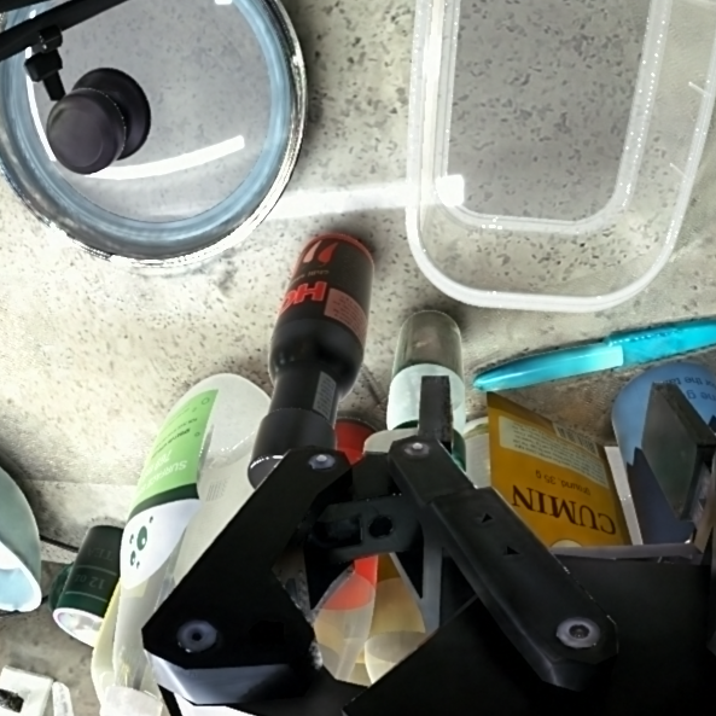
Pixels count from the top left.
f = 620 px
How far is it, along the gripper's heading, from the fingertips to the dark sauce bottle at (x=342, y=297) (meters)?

Close to 0.133 m.

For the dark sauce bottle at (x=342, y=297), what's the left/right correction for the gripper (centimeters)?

For the dark sauce bottle at (x=342, y=297): 7.8 cm left.

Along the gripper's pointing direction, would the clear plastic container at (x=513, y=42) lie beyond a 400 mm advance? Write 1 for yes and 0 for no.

0

